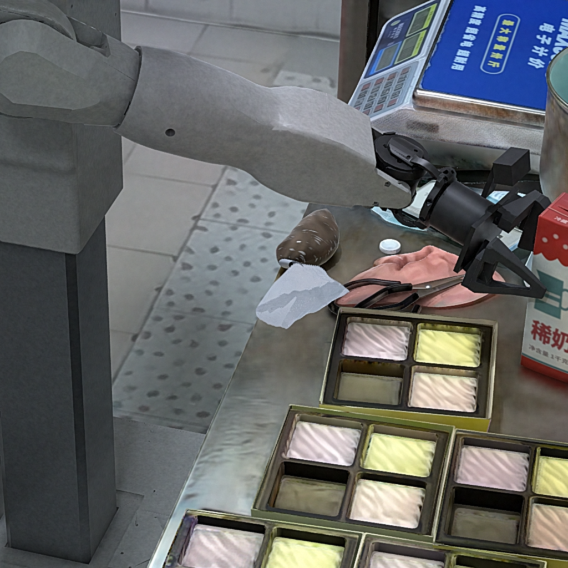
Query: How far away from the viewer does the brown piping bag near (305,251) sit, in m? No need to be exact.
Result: 2.3 m
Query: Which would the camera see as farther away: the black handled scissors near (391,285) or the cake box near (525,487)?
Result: the black handled scissors
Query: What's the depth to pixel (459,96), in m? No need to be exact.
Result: 2.4 m
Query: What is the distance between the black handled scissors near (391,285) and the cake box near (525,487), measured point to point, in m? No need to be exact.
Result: 0.4 m
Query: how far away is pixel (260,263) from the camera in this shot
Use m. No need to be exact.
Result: 3.7 m
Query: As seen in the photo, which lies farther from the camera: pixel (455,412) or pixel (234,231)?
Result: pixel (234,231)
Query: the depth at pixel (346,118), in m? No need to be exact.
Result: 2.1 m
